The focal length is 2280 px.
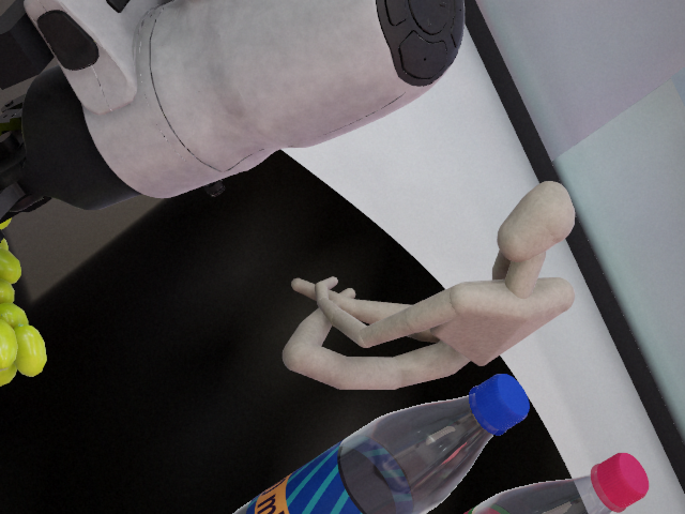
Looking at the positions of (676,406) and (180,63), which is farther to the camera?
(676,406)

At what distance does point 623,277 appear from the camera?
9.200 feet

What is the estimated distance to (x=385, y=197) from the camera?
8.494ft

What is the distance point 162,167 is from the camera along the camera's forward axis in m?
1.079

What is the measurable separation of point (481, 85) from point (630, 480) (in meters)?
1.604

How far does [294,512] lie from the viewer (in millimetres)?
1361

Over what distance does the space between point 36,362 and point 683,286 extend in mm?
1639

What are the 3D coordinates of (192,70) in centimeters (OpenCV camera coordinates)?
(-6.9, -8.6, 104.8)

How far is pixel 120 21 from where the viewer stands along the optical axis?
3.518 ft

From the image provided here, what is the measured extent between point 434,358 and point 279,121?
23.93 inches

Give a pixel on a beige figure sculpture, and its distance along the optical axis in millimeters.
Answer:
(496, 314), 1510 millimeters

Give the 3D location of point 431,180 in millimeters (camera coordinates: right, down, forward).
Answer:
(105, -90, 2688)

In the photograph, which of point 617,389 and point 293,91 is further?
point 617,389

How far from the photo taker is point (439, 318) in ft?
4.953

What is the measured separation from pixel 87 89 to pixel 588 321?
177.3 cm

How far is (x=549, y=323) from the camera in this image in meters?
2.715

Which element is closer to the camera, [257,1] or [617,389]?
[257,1]

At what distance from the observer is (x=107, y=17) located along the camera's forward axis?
3.506ft
